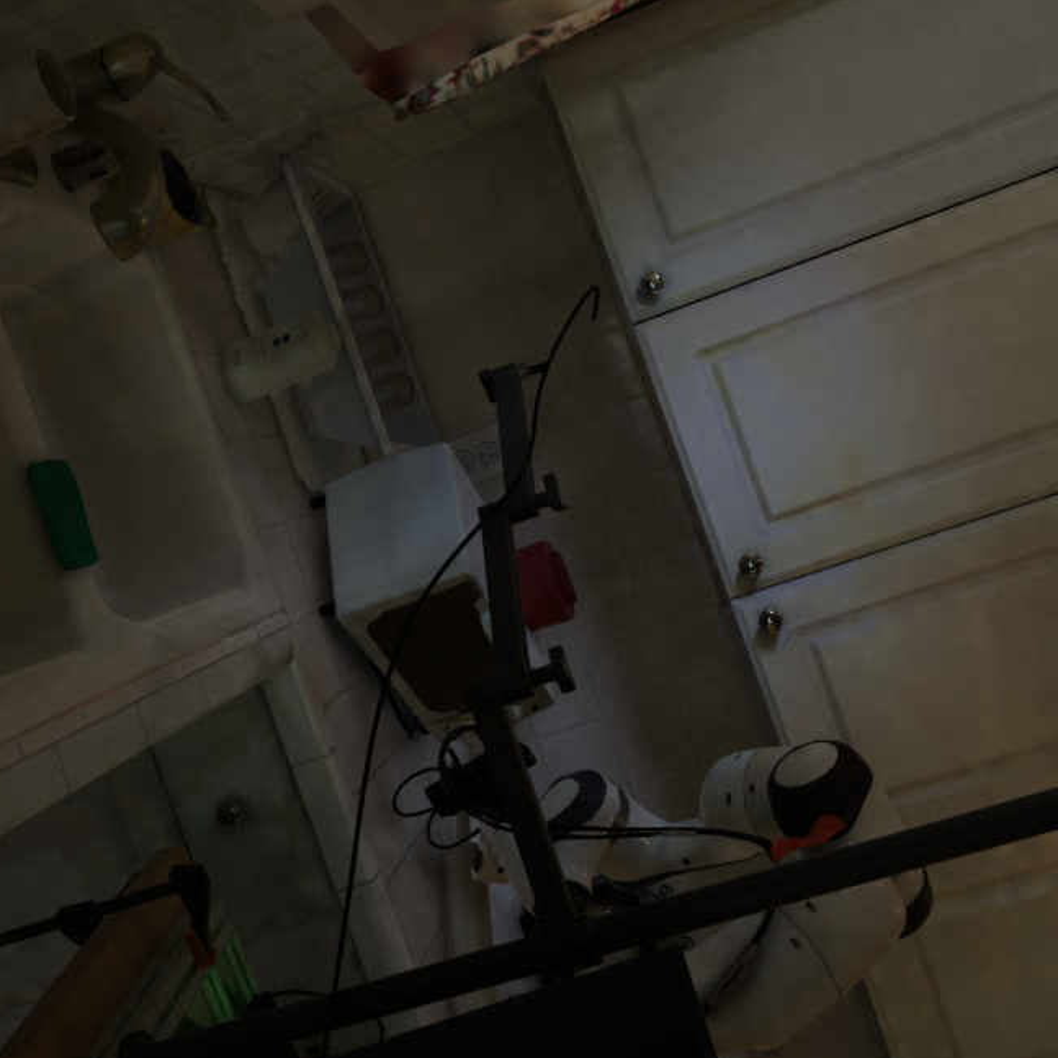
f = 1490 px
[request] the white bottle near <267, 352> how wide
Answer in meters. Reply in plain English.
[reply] Approximately 0.08m.
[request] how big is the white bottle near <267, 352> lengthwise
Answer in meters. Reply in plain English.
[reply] Probably 0.15m.
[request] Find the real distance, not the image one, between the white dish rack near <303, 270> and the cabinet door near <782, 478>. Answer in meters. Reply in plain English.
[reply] Just about 0.69m.
